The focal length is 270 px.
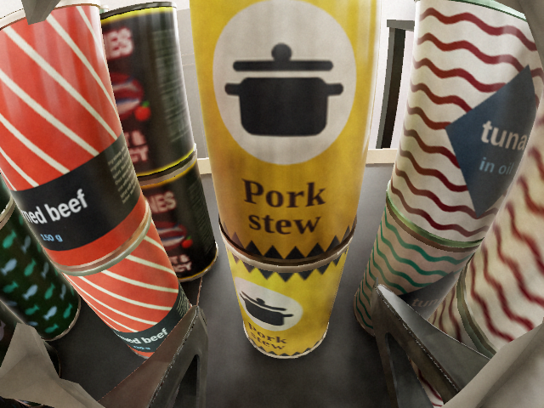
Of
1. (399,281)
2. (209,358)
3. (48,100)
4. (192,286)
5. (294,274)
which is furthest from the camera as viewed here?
(192,286)

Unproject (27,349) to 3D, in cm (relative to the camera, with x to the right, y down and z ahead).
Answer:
(-1.4, 0.8, 0.9)

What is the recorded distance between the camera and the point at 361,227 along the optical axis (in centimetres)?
22.4

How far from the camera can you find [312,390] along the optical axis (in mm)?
120

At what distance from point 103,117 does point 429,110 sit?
4.10 inches

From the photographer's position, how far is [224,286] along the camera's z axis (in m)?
0.180

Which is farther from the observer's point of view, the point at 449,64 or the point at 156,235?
the point at 156,235

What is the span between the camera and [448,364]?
4.8 centimetres

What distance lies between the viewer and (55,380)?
0.37 inches

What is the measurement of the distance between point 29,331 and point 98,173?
0.077m

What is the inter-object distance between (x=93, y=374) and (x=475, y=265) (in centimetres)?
20.6

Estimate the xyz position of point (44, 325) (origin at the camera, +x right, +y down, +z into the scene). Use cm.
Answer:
(-15.7, 8.4, 12.2)

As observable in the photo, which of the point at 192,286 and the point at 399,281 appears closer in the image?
the point at 399,281

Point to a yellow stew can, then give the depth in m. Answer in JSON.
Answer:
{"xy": [292, 321], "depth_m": 0.107}

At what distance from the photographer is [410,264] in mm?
101

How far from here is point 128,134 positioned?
113mm

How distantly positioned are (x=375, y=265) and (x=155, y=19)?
6.23 inches

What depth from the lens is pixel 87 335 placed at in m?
0.140
